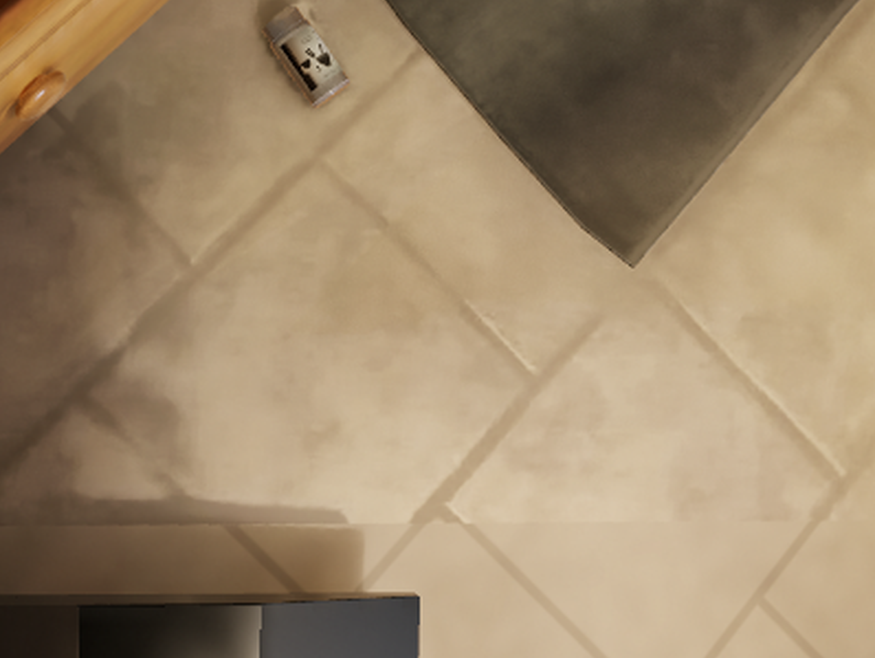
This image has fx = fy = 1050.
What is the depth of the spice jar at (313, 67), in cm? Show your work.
Real span ≈ 9.1 cm
Endpoints: (277, 15), (333, 96)
Span in pixels = sqrt((333 - 277)^2 + (96 - 15)^2) = 98 px
Distance from the camera = focal length * real span / span in pixels = 1050 * 9.1 / 98 = 97.5 cm
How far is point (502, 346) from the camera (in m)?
1.018
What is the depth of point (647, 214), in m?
1.055
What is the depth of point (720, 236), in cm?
107.6
